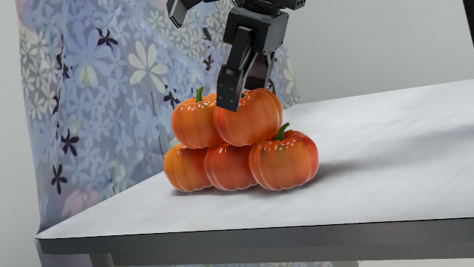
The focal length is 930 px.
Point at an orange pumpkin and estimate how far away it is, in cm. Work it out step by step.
Location: (271, 167)
Edges: (255, 179), (313, 141)
Size in the image = √((313 − 255)² + (179 − 141)²) = 69 px
Physical size ≈ 8.5 cm
Depth = focal length × physical size ÷ size in the image = 930 × 8.5 ÷ 69 = 114.6 cm
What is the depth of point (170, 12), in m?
1.423
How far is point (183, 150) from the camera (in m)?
1.246
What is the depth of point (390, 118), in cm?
139.4
